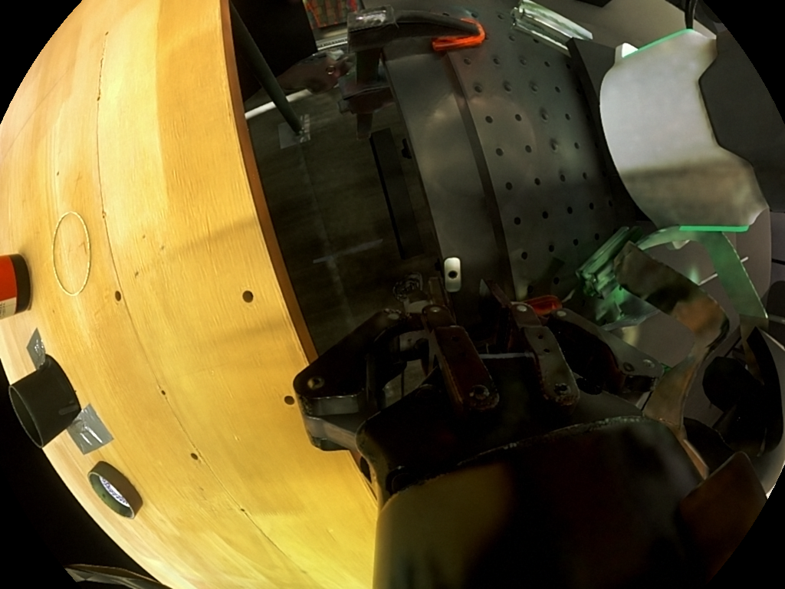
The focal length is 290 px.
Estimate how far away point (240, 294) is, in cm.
18.1
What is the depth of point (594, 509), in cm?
2.4
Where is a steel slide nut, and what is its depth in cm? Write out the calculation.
Location: (448, 264)
Edge pixels: (451, 256), (452, 291)
Size in the image = √((452 − 451)² + (291 − 256)²) = 35 px
Physical size ≈ 2.4 cm
Depth = focal length × physical size / size in the image = 290 × 2.4 / 35 = 19.9 cm
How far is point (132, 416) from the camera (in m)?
0.19
